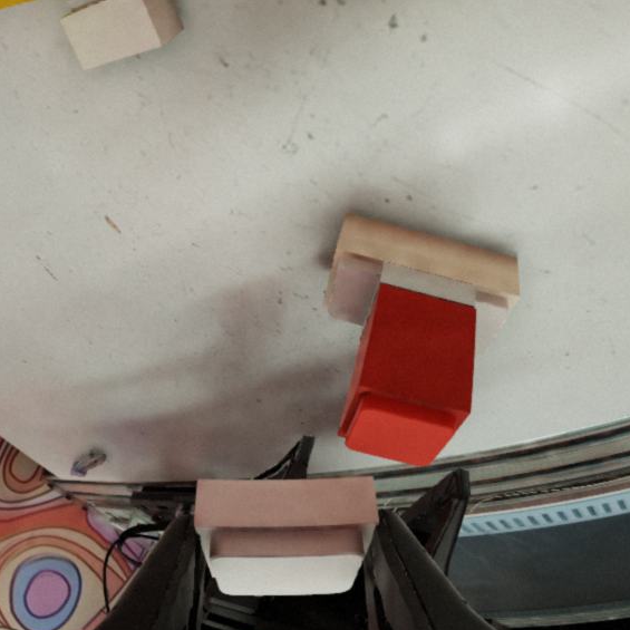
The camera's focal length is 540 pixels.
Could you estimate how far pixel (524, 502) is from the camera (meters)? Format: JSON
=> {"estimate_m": 0.340}
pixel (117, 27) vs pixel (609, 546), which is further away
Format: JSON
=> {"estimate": "pixel (609, 546)"}
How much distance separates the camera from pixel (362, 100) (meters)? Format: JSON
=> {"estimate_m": 0.151}
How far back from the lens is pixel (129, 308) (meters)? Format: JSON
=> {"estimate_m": 0.263}
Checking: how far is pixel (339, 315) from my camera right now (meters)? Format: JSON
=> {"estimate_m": 0.190}
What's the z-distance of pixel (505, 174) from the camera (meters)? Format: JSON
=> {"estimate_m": 0.158}
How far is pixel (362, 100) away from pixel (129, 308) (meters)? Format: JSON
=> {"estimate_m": 0.168}
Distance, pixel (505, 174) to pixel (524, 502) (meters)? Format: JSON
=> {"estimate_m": 0.266}
